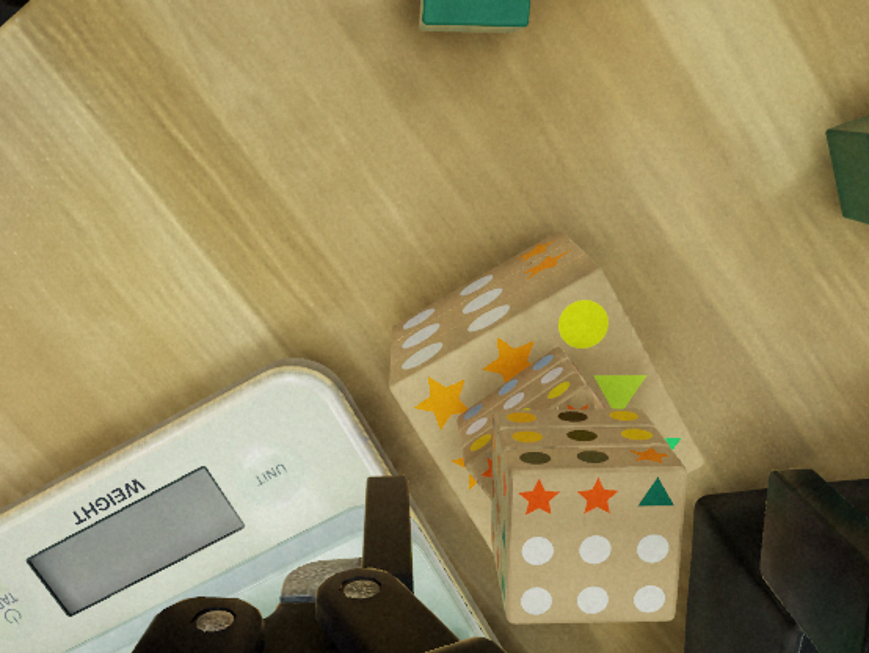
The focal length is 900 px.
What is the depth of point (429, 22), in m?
0.214
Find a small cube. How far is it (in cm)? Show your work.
Position in the image: (562, 554)
Edge pixels: (587, 410), (590, 623)
Apparent span = √((590 - 587)² + (623 - 410)²) = 213 px
True span ≈ 4.0 cm
Distance = focal length · true span / apparent span = 900 · 4.0 / 213 = 16.9 cm
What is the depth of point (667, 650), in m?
0.296
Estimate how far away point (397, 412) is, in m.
0.271
